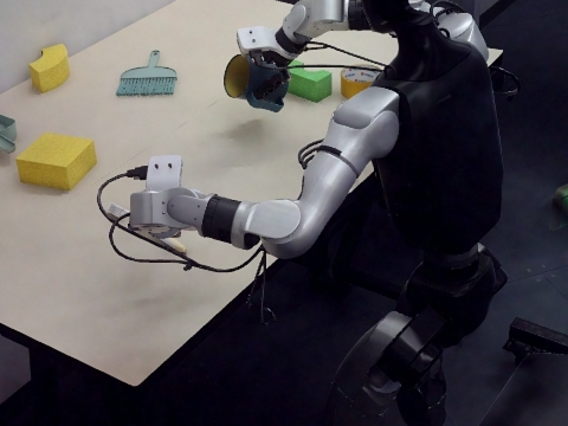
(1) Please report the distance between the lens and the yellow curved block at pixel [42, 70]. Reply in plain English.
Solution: The scene depth at the yellow curved block at pixel [42, 70] is 2.10m.
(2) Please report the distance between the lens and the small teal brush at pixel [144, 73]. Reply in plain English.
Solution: The scene depth at the small teal brush at pixel [144, 73] is 2.16m.
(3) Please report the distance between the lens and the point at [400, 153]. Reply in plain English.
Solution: The scene depth at the point at [400, 153] is 1.46m.
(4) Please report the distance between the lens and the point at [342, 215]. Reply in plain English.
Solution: The scene depth at the point at [342, 215] is 2.84m.
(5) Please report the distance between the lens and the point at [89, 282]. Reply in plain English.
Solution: The scene depth at the point at [89, 282] is 1.59m.
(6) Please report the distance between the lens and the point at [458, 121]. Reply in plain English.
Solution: The scene depth at the point at [458, 121] is 1.45m.
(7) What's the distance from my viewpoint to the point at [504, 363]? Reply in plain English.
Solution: From where the picture was taken, the point at [504, 363] is about 2.53m away.
